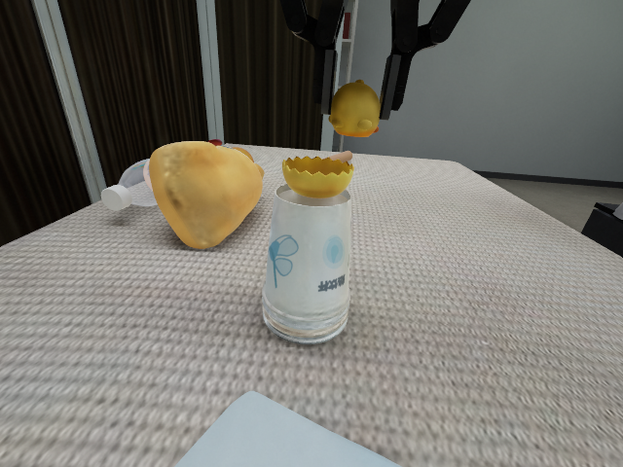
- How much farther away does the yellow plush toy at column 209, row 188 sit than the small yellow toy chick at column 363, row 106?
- 5.1 in.
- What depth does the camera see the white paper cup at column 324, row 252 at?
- 7.5 in.
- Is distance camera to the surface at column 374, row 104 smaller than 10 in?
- Yep.
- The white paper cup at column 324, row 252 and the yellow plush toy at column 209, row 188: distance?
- 7.2 in.
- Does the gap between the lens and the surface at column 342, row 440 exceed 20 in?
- Nope.
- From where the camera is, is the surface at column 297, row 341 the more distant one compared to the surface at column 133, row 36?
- Nope.
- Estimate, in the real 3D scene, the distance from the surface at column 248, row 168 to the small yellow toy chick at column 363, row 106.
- 8.5 in.
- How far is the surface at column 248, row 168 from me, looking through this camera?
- 14.5 in.
